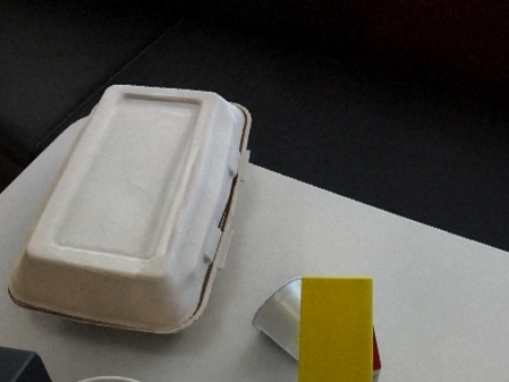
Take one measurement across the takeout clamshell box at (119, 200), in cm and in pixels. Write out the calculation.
Physical size ≈ 14.1 cm
Edges: (51, 185), (230, 226)
Size in pixels = √((230 − 51)² + (226 − 185)²) = 184 px
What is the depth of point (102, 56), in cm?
109.9
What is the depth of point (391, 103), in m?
0.937
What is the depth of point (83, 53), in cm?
111.2
